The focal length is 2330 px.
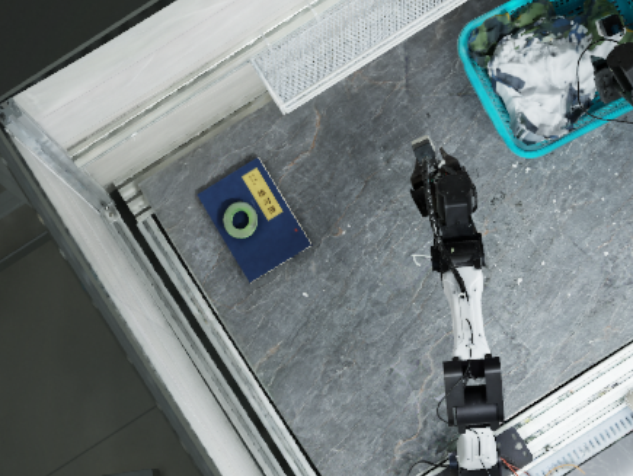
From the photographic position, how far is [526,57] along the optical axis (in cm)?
406.3

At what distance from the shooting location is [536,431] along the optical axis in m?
4.09

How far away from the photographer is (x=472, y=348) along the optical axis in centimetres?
369.6

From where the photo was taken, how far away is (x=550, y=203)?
162.91 inches

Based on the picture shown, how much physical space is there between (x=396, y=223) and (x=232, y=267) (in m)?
0.30

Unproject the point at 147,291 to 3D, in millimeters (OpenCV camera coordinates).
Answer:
(-305, 97, 4205)

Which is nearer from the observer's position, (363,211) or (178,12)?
(178,12)

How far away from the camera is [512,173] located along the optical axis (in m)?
4.15

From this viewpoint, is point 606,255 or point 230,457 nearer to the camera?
point 230,457

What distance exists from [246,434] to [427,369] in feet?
1.13

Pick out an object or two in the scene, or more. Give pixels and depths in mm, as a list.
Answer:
- olive green clothing (502, 26): 4080 mm
- dark blue book (281, 226): 4137 mm
- green ring (253, 216): 4128 mm

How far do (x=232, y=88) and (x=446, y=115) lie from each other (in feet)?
1.28

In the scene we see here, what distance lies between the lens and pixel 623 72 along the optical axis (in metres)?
3.82

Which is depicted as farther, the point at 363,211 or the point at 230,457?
the point at 363,211

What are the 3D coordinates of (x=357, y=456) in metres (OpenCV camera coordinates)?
(0.072, 0.385, 4.103)

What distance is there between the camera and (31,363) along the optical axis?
163.12 inches

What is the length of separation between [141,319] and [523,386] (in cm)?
83.6

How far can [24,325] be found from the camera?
13.619ft
